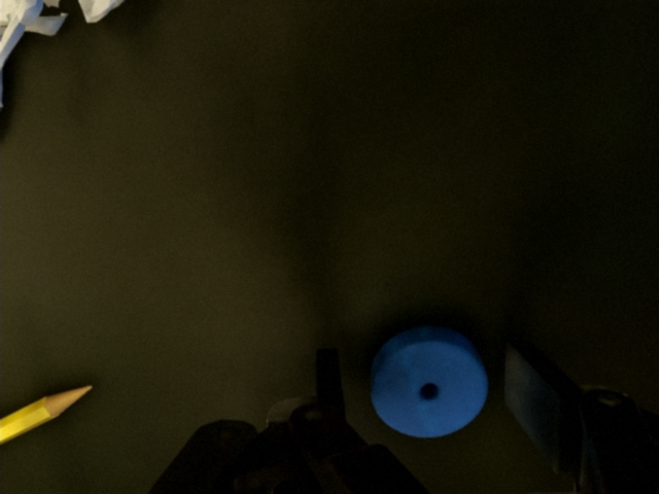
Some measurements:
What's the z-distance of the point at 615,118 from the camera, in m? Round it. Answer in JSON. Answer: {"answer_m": 0.14}
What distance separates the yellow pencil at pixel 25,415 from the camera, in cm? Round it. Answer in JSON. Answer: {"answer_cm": 17}
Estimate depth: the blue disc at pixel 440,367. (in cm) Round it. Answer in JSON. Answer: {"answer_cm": 16}
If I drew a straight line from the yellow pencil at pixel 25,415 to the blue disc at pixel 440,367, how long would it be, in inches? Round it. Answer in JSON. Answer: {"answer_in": 5}
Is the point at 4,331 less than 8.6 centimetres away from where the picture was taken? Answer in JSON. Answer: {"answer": false}
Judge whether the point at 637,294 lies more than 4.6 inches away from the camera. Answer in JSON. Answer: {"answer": true}
